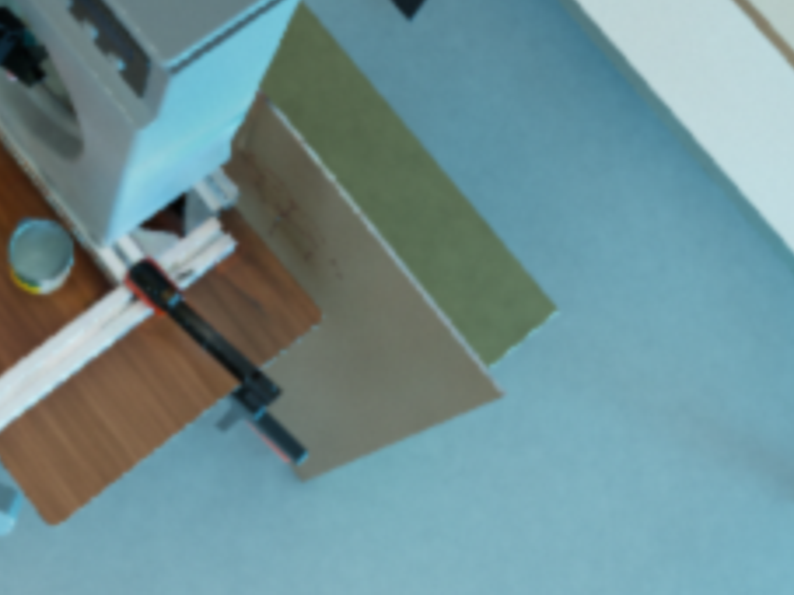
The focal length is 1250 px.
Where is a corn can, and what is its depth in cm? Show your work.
Location: (43, 250)
Edge pixels: (7, 246), (72, 255)
Size in the image = sqrt((72 - 7)^2 + (255 - 246)^2) = 66 px
Real size: about 6.7 cm
Distance = focal length * real size / size in the image = 1250 * 6.7 / 66 = 126.9 cm
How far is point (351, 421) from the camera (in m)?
1.639
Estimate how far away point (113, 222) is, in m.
1.214
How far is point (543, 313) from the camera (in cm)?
156.1
